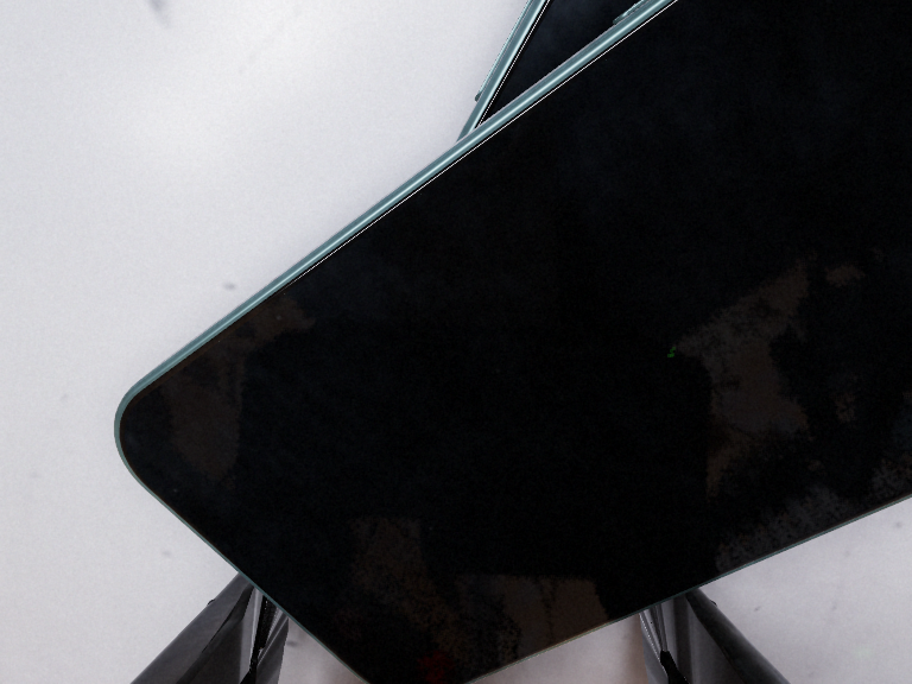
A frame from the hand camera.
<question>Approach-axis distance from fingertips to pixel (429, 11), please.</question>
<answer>20 mm</answer>
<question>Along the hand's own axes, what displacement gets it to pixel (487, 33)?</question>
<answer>right 2 mm, then up 87 mm, then forward 19 mm</answer>
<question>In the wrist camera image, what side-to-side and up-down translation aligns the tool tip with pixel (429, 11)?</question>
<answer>left 5 mm, then up 89 mm</answer>
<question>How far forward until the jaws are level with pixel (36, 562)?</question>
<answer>7 mm</answer>
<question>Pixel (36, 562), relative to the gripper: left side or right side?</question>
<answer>left</answer>
